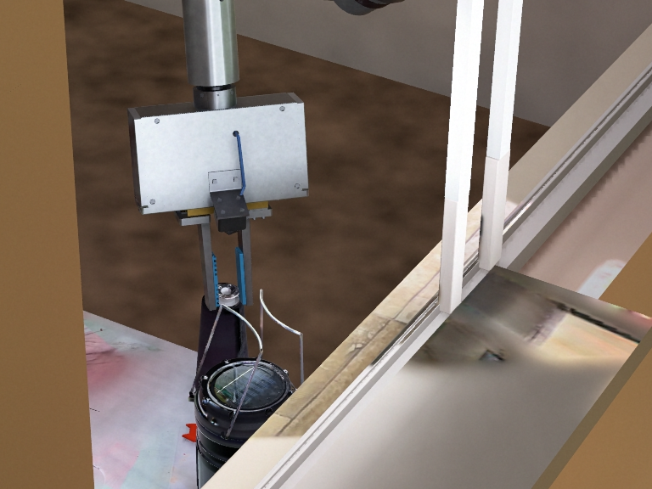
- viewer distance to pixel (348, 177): 3.58 m
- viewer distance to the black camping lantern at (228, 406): 1.49 m
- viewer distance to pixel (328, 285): 3.28 m
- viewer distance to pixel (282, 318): 3.20 m
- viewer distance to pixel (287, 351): 3.13 m
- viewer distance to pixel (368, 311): 3.22 m
